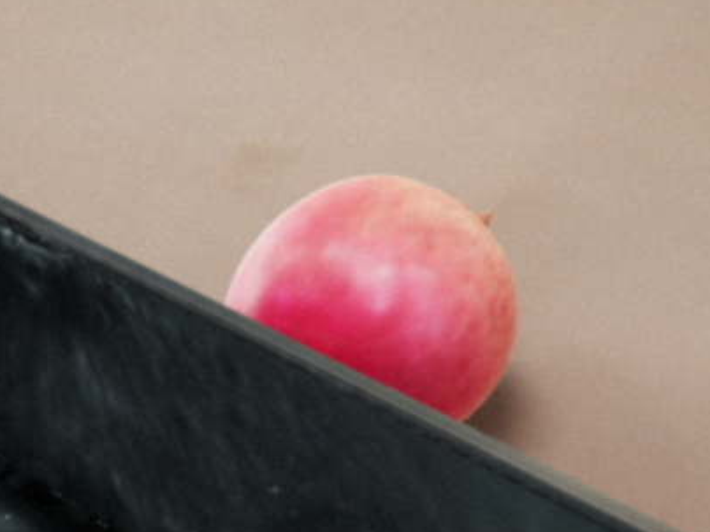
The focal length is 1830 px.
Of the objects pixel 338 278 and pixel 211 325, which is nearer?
pixel 211 325

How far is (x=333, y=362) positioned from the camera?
37.8 cm

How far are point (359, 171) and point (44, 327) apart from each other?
18.0 centimetres

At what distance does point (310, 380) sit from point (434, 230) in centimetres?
10.0

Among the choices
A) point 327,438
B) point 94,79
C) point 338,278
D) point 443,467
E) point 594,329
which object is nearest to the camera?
point 443,467

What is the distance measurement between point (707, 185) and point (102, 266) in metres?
0.230

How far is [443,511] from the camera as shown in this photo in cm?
37.1

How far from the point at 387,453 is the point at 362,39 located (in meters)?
0.339

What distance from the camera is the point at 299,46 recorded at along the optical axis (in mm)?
696

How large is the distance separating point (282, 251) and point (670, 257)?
139 mm

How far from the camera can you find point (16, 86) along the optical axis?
0.712m

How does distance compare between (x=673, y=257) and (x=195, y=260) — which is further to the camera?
(x=195, y=260)

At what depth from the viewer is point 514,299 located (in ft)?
1.601

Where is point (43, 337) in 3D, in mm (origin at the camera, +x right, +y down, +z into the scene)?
(-80, 18, 471)

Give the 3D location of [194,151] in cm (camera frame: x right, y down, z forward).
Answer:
(-5.7, -4.0, 65.0)

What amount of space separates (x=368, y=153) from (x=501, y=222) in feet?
0.220

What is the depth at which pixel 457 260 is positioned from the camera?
0.469m

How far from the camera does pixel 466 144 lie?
622 millimetres

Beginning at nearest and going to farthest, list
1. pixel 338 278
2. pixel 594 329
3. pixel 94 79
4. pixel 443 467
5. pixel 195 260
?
pixel 443 467 < pixel 338 278 < pixel 594 329 < pixel 195 260 < pixel 94 79

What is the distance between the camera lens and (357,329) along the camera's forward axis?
1.503 ft

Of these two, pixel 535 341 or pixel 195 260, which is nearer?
pixel 535 341

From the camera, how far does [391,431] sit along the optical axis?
1.214 feet

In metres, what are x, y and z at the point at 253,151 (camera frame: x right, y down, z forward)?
(-0.035, -0.040, 0.643)
